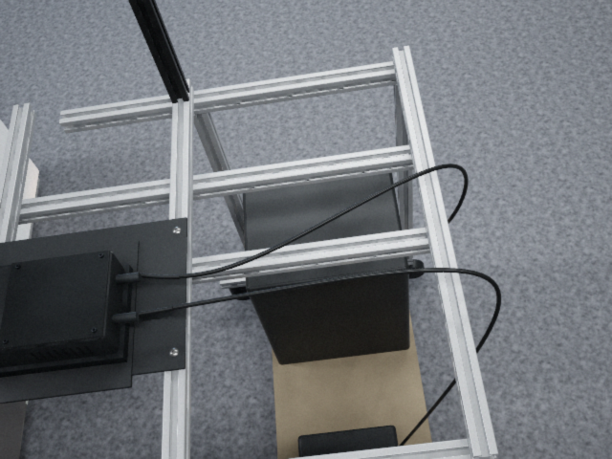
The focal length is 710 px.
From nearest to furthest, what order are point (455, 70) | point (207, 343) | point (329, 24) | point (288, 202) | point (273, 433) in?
point (288, 202) → point (273, 433) → point (207, 343) → point (455, 70) → point (329, 24)

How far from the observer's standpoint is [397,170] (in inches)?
30.21

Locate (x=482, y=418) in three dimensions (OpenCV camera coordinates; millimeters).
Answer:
(144, 154, 582)

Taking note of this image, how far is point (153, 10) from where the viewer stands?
2.295ft

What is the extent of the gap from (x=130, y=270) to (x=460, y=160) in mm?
852

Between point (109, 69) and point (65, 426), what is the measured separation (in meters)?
0.828

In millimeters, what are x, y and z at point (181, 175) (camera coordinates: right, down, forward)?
(-134, -58, 763)

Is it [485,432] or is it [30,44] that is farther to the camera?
[30,44]

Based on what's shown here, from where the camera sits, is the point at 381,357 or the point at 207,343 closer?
the point at 381,357

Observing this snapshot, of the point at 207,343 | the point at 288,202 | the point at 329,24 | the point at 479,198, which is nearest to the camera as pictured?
the point at 288,202

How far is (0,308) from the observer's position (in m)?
0.637

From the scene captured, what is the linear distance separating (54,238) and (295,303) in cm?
32.6

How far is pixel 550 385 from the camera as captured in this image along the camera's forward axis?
1.127 meters

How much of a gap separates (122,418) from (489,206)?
0.747 meters

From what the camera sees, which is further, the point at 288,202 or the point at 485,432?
the point at 288,202

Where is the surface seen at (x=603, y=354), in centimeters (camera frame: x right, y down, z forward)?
(47.8, 20.0, 114.2)

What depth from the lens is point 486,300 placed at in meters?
1.217

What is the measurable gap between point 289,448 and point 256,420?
131 millimetres

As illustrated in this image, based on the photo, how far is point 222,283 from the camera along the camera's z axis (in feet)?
3.983

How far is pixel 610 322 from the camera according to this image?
3.832 ft

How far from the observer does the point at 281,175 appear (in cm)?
76.3

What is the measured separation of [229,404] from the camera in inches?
46.40

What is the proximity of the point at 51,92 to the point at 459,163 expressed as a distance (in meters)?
0.929
